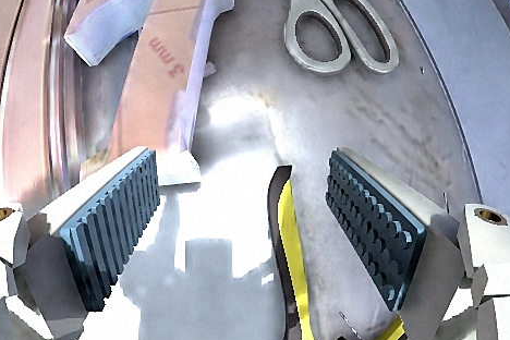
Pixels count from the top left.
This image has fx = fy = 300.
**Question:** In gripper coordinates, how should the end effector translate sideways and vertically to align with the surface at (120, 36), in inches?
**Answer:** left by 3.1, then up by 2.5

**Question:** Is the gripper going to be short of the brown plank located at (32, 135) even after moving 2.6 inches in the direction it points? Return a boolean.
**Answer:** false

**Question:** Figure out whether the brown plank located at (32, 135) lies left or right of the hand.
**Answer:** left

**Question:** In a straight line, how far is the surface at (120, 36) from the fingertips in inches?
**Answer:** 5.5

